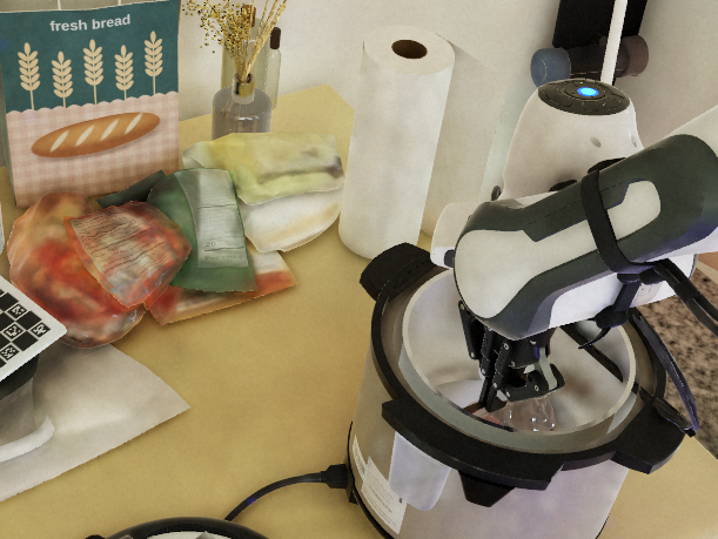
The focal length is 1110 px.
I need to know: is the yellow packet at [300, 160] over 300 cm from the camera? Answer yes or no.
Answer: No
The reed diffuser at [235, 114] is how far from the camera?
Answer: 147 cm
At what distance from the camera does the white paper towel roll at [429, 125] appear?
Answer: 128 cm
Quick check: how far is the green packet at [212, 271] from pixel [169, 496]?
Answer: 31 cm
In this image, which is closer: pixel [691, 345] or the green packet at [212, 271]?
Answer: The green packet at [212, 271]
